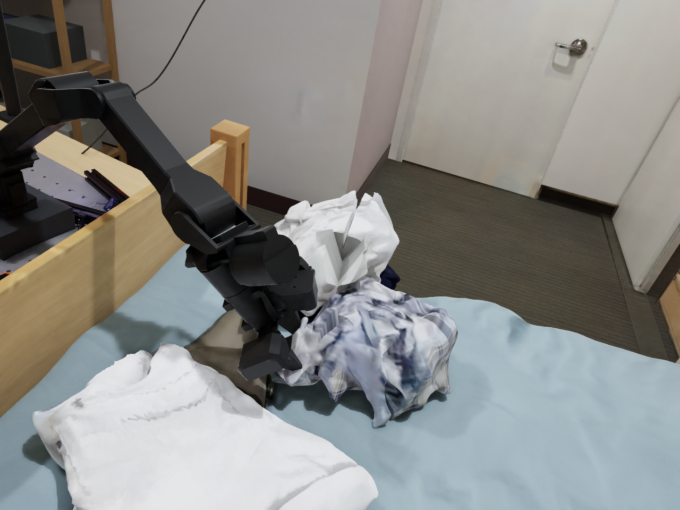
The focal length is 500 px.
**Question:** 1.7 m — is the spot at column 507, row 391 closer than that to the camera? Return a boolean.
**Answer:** true

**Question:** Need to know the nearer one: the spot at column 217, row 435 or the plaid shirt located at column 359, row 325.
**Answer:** spot at column 217, row 435

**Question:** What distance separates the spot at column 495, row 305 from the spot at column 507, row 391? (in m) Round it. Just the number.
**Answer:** 0.21

